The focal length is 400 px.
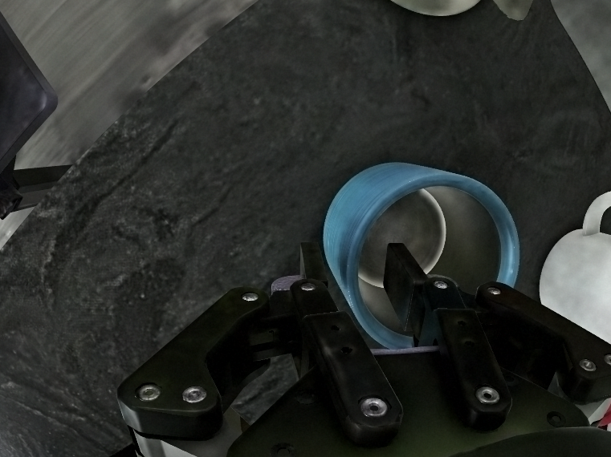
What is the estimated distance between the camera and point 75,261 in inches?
9.38

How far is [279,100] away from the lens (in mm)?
228

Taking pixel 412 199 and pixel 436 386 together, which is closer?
pixel 436 386

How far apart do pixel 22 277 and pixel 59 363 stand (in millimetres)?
72

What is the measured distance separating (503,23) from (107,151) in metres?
0.274

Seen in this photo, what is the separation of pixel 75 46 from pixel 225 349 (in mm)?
1239

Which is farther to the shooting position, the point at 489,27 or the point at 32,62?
the point at 32,62

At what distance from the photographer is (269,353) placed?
122 millimetres

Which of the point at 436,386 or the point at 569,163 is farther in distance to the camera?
the point at 569,163

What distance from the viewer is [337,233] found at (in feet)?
0.613

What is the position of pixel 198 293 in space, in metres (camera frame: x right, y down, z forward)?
(-0.068, 0.041, 0.247)

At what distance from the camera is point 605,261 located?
0.197 m

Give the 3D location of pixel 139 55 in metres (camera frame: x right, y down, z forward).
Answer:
(-0.466, -0.494, 0.998)

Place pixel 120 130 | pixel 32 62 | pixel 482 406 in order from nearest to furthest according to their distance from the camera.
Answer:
pixel 482 406 < pixel 120 130 < pixel 32 62

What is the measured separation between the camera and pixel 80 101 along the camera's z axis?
100.9 centimetres

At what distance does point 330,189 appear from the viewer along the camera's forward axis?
240 mm

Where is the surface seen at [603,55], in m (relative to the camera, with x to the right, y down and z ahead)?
(0.378, -0.214, 0.376)

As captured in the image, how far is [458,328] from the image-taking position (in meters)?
0.098

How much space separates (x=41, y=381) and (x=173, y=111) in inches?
9.25

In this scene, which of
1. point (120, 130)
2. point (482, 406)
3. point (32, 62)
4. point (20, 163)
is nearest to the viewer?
point (482, 406)

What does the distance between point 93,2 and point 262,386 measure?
47.56 inches

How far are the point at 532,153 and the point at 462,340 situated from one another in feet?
0.676

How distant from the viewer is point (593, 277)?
201mm
